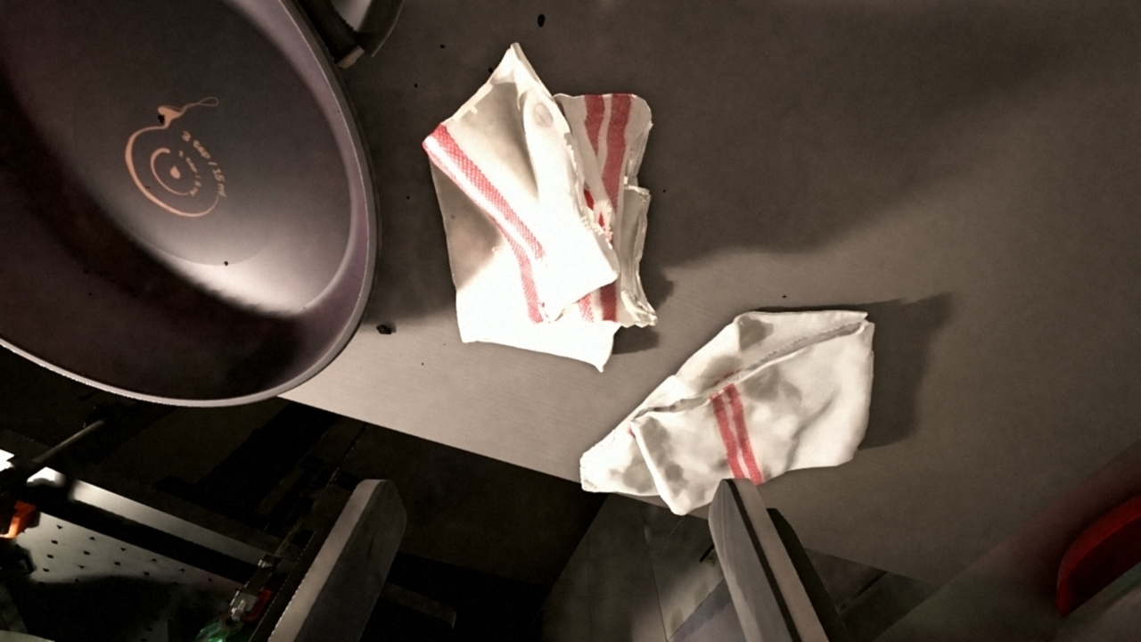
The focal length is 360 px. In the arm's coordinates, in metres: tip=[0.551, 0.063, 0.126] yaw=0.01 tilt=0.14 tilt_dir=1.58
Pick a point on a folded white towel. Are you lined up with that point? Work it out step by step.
Folded white towel: pixel (810, 379)
Where the gripper would land: (564, 304)
Error right in the picture ≈ 0.205 m
Error up in the picture ≈ -0.084 m
Picture right, in the arm's axes = (cos(yaw), sin(yaw)) = (cos(0.01), sin(0.01)) = (1.000, 0.010)
Picture up, in the arm's axes = (-sin(yaw), cos(yaw)) = (-0.010, 1.000)
Move = error right · picture right + error up · picture up = 0.205 · (1.000, 0.010) + (-0.084) · (-0.010, 1.000) = (0.206, -0.082) m
New position = tip + move = (0.551, 0.063) + (0.206, -0.082) = (0.757, -0.019) m
Length of the move = √(0.206² + (-0.082)²) = 0.222 m
Lined up (within 0.02 m)? 0.222 ≥ 0.02, so no
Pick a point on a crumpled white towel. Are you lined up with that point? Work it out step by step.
Crumpled white towel: pixel (541, 183)
Where the gripper would land: (564, 304)
Error right in the picture ≈ -0.012 m
Error up in the picture ≈ 0.071 m
Picture right, in the arm's axes = (cos(yaw), sin(yaw)) = (cos(0.01), sin(0.01)) = (1.000, 0.010)
Picture up, in the arm's axes = (-sin(yaw), cos(yaw)) = (-0.010, 1.000)
Move = error right · picture right + error up · picture up = -0.012 · (1.000, 0.010) + 0.071 · (-0.010, 1.000) = (-0.013, 0.071) m
New position = tip + move = (0.551, 0.063) + (-0.013, 0.071) = (0.538, 0.134) m
Length of the move = √((-0.013)² + 0.071²) = 0.072 m
Lined up (within 0.02 m)? 0.072 ≥ 0.02, so no
